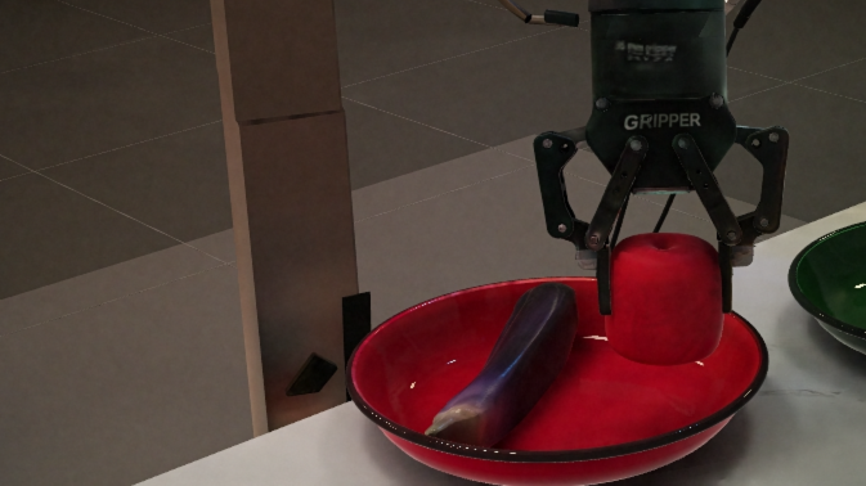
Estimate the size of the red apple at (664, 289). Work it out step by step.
Physical size: about 7.5 cm
Endpoints: (664, 233), (664, 366)
Size in pixels = 366 - 233 = 133 px
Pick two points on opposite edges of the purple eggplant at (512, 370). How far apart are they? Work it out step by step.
Physical size: about 4.0 cm
Endpoints: (489, 354), (544, 393)
Size in pixels = sqrt((544 - 489)^2 + (393 - 354)^2) = 67 px
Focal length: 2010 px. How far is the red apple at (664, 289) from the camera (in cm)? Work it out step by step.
Distance from the camera = focal length * physical size / size in pixels = 2010 * 7.5 / 133 = 113.3 cm
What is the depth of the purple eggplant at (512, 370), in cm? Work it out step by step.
Distance from the camera = focal length * physical size / size in pixels = 2010 * 4.0 / 67 = 120.0 cm
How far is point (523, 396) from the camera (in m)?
1.159
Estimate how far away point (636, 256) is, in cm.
110.5
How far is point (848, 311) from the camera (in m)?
1.297
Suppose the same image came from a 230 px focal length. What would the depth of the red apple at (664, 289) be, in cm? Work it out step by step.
Distance from the camera = focal length * physical size / size in pixels = 230 * 7.5 / 133 = 13.0 cm
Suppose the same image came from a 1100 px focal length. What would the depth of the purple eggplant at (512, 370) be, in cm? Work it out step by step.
Distance from the camera = focal length * physical size / size in pixels = 1100 * 4.0 / 67 = 65.7 cm
